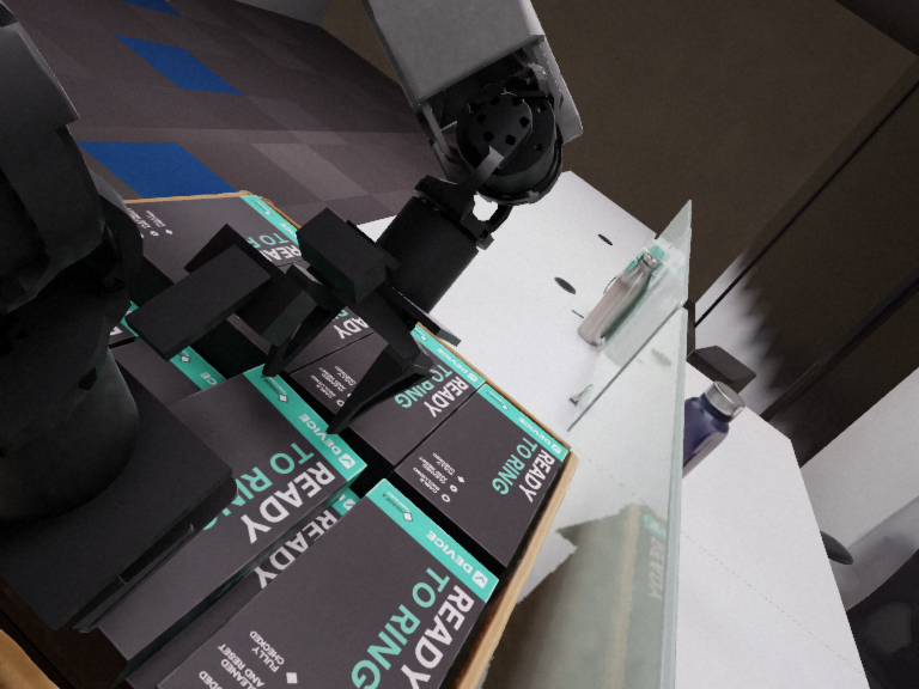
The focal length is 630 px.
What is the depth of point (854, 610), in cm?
159.5
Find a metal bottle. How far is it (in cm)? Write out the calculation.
Pixel: (604, 321)
Edge pixels: (586, 343), (655, 257)
Apparent size = sqrt((655 - 586)^2 + (343 - 257)^2) = 110 px
Physical size ≈ 25.5 cm
Depth = focal length * physical size / apparent size = 630 * 25.5 / 110 = 146.0 cm
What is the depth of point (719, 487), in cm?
128.8
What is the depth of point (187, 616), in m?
0.303
